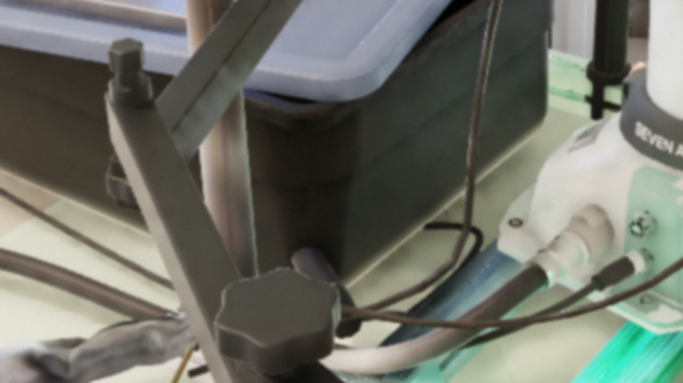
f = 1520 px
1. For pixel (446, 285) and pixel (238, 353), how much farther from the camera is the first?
My estimate is 65 centimeters.
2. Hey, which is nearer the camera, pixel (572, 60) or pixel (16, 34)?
Pretty sure it's pixel (16, 34).
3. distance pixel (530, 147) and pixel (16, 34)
47 centimeters or so.
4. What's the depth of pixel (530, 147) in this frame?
Depth: 132 centimeters.
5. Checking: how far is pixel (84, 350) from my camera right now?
103 centimeters, roughly.
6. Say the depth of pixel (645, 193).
Roughly 101 centimeters from the viewpoint.
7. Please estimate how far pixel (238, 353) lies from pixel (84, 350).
Straight line: 60 centimeters.
